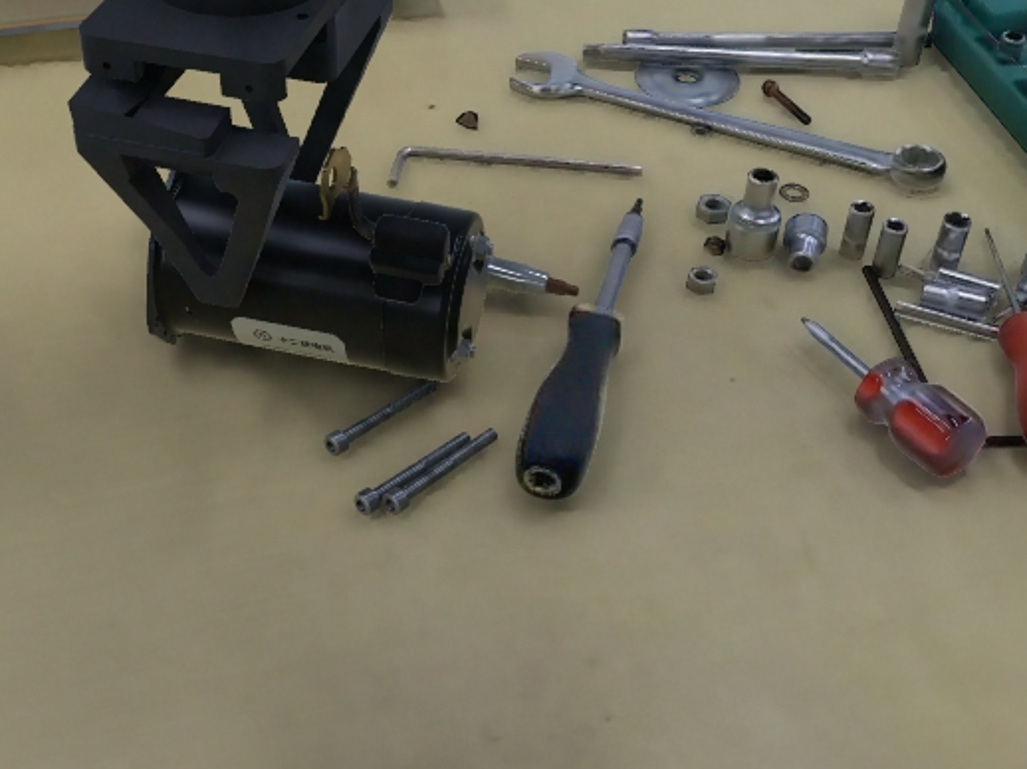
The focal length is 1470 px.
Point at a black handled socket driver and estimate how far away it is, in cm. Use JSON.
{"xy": [570, 419], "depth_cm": 49.8}
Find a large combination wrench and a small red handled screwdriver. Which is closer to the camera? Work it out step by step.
Large combination wrench: pixel (924, 161), depth: about 66.0 cm
Small red handled screwdriver: pixel (930, 409), depth: about 50.9 cm
Depths: 50.9 < 66.0
Answer: small red handled screwdriver
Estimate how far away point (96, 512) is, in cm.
49.5
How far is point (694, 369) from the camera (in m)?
0.558
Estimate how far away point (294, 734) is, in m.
0.433
